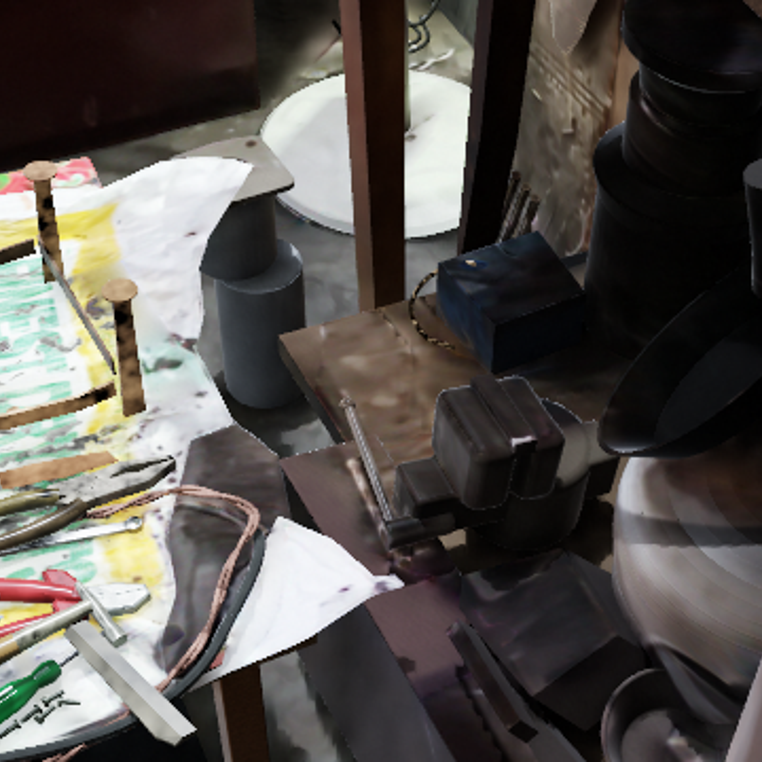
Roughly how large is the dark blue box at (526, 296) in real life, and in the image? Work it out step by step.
Physical size ~ 15.1 cm
Endpoints: (446, 326), (575, 278)
Size in the image = sqrt((575 - 446)**2 + (326 - 278)**2) = 138 px
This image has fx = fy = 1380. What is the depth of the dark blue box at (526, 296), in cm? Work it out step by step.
Distance = focal length * physical size / size in the image = 1380 * 15.1 / 138 = 151.0 cm
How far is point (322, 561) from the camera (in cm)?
112.7
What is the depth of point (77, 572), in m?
1.11
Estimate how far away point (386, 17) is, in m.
1.26
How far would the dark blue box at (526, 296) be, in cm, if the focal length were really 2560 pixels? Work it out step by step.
Distance = focal length * physical size / size in the image = 2560 * 15.1 / 138 = 280.1 cm
